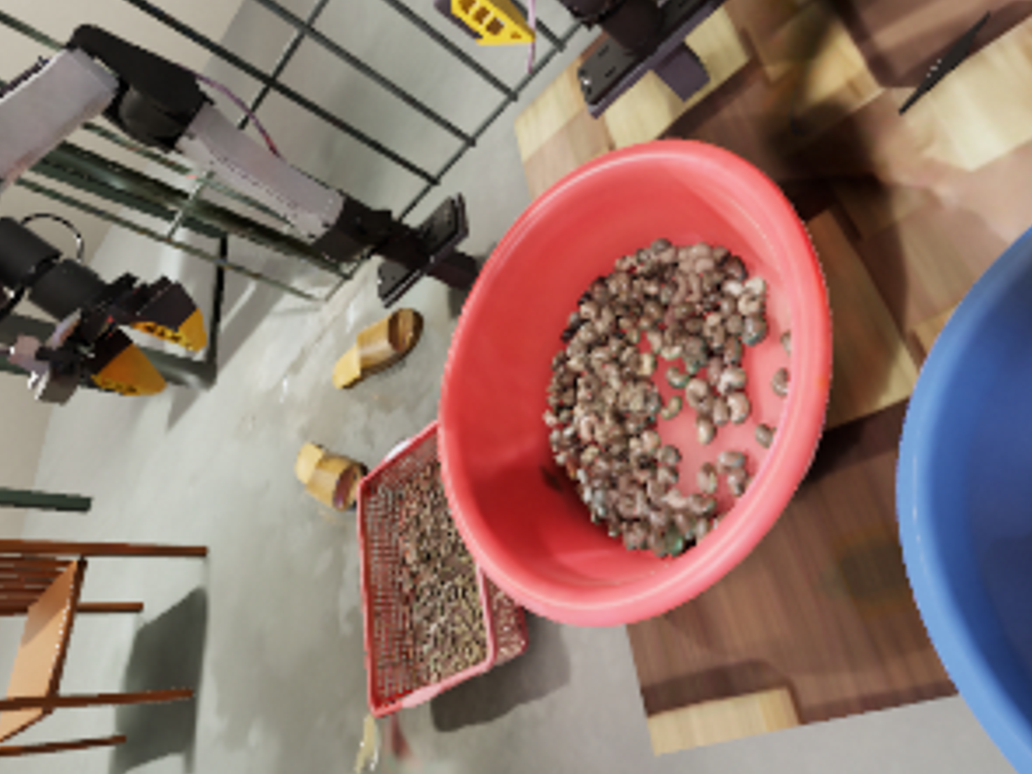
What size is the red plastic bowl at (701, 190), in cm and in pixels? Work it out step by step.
True span ≈ 43.4 cm
Opposite edges: (525, 609), (748, 163)
Span in the image = √((748 - 525)² + (609 - 163)²) = 499 px
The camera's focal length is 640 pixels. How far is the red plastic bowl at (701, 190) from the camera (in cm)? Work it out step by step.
Distance from the camera = focal length · true span / span in the image = 640 · 43.4 / 499 = 55.7 cm
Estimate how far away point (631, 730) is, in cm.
65.8
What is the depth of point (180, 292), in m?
0.649
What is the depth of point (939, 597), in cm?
36.5
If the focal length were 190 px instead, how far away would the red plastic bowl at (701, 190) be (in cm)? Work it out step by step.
Distance from the camera = focal length · true span / span in the image = 190 · 43.4 / 499 = 16.5 cm
